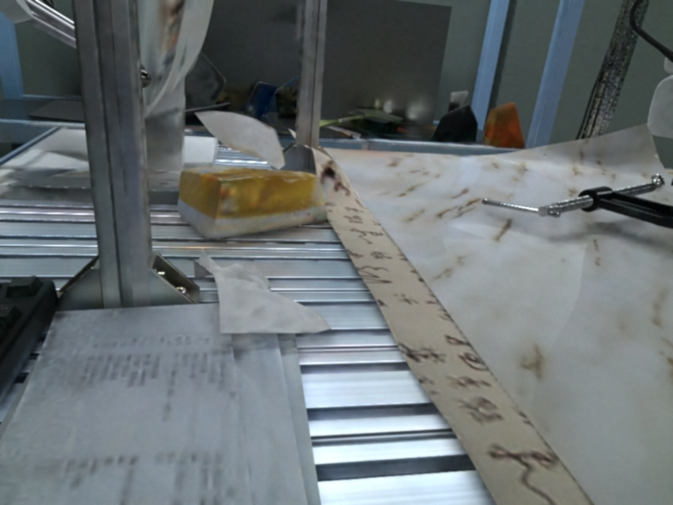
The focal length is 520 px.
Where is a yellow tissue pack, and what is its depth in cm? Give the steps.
Position in the image: (263, 198)
Endpoints: (178, 204), (323, 197)
Apparent size = √((323 − 178)² + (204 − 197)²) = 145 px
Physical size ≈ 14.8 cm
Depth = focal length × physical size / apparent size = 520 × 14.8 / 145 = 53.1 cm
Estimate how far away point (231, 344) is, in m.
0.310
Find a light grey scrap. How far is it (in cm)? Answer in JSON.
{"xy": [244, 315], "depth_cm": 32.8}
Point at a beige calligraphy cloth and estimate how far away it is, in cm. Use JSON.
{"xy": [496, 421], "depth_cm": 27.5}
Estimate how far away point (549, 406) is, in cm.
29.5
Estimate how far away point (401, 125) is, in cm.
193.3
